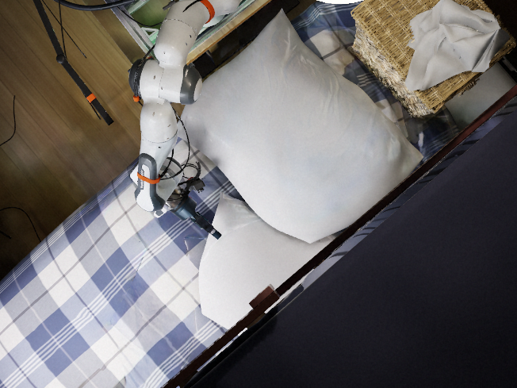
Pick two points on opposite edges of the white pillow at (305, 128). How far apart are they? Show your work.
Physical span ~ 50.5 cm
Edges: (240, 194), (352, 82)
Span in pixels = sqrt((352 - 240)**2 + (194 - 82)**2) = 158 px
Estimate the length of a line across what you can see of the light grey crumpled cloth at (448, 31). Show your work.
Physical span ~ 21.7 cm
Edges: (439, 0), (461, 72)
Span in pixels = sqrt((461 - 439)**2 + (72 - 0)**2) = 75 px
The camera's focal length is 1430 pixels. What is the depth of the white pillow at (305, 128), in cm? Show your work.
Distance = focal length * physical span / span in pixels = 1430 * 50.5 / 158 = 457.1 cm
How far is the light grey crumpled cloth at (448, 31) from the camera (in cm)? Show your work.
Distance = focal length * physical span / span in pixels = 1430 * 21.7 / 75 = 413.7 cm
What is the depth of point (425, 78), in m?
4.108
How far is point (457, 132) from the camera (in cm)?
463.7
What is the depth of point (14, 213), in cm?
540.9
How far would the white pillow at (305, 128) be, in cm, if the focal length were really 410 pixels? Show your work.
Distance = focal length * physical span / span in pixels = 410 * 50.5 / 158 = 131.0 cm
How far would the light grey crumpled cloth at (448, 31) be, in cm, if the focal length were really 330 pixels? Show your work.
Distance = focal length * physical span / span in pixels = 330 * 21.7 / 75 = 95.5 cm
